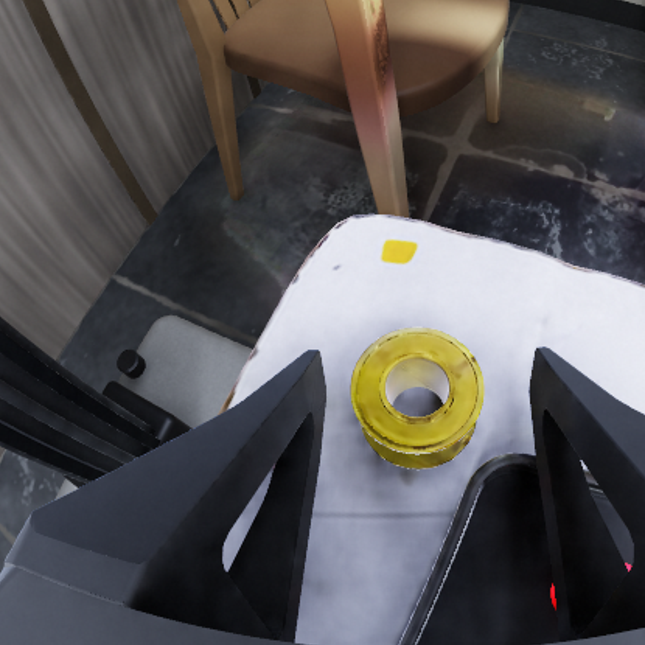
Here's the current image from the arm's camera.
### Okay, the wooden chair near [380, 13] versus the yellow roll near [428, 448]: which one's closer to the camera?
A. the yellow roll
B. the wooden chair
A. the yellow roll

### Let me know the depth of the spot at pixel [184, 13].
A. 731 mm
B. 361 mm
A. 731 mm

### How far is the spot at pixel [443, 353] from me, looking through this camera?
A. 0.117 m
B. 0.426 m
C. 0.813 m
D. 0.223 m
A. 0.117 m

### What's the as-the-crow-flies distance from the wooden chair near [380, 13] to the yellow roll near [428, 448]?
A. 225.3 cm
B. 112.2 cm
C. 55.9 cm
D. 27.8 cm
C. 55.9 cm

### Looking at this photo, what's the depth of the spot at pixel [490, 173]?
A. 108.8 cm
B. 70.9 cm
A. 108.8 cm

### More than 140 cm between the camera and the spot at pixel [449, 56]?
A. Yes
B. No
B. No

